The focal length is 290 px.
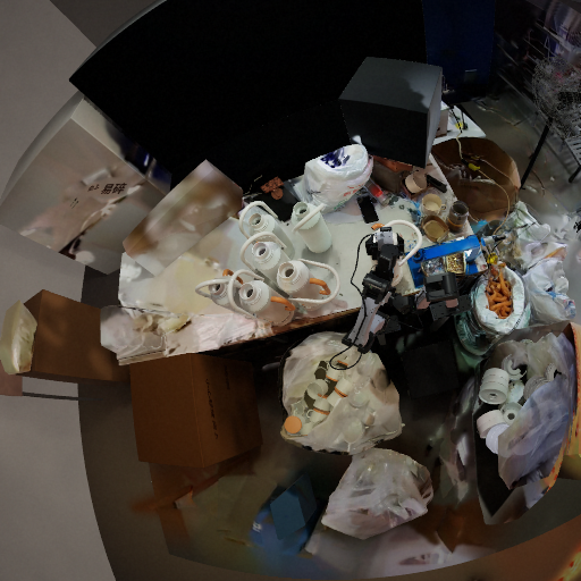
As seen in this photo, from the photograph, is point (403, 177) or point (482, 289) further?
point (403, 177)

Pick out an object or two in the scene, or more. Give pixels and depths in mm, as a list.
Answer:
- blue hand press (438, 249): 1185 mm
- white container (271, 227): 1387 mm
- beige cup (434, 204): 1423 mm
- box (163, 225): 1751 mm

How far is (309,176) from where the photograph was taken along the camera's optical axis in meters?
1.486

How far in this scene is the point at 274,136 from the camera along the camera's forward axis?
6.288ft

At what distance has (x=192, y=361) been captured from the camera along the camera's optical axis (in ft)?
5.083

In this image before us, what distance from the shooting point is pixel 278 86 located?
5.571ft

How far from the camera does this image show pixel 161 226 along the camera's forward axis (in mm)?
1750

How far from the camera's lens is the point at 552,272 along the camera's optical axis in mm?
1113

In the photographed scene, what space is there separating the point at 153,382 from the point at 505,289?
2188mm

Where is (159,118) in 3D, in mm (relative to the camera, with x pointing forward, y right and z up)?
(1738, -987, 1295)

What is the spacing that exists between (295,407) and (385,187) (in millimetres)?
1385

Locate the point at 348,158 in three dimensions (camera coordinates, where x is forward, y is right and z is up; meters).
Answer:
(1.228, 0.273, 0.618)

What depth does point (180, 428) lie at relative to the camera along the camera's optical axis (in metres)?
1.433

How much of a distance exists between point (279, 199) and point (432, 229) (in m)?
0.947

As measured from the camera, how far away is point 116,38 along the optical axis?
1.036 m

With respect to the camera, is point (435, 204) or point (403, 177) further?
point (403, 177)

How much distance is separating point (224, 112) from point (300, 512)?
2.871m

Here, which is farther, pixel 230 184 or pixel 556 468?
pixel 230 184
